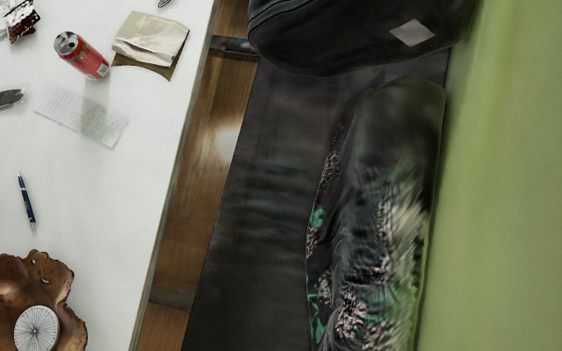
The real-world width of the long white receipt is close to 7.8 cm.
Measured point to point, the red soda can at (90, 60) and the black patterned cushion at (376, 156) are 66.7 cm apart.
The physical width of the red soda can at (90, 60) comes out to 6.4 cm.
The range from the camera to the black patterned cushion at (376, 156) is 89.0 cm.
